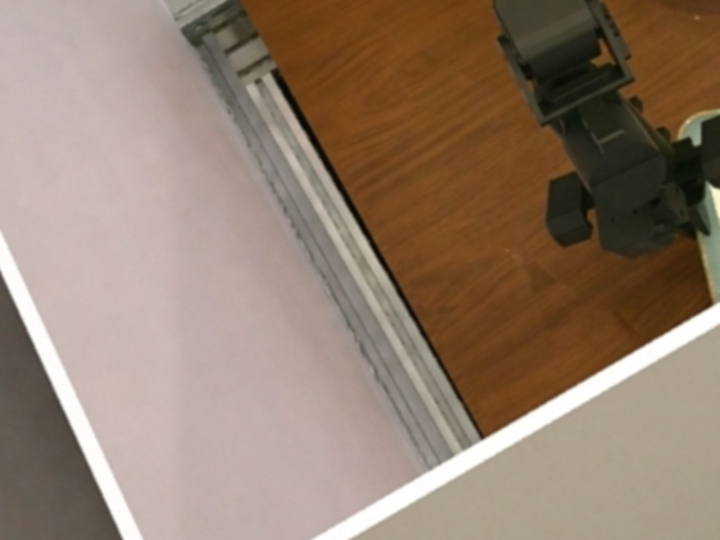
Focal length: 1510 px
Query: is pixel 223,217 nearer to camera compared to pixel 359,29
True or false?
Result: True
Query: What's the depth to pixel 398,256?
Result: 1.43 m
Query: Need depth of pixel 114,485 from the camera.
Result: 0.44 m
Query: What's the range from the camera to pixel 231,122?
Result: 1.51 m
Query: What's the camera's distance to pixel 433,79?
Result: 1.47 m
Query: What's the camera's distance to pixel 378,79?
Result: 1.49 m
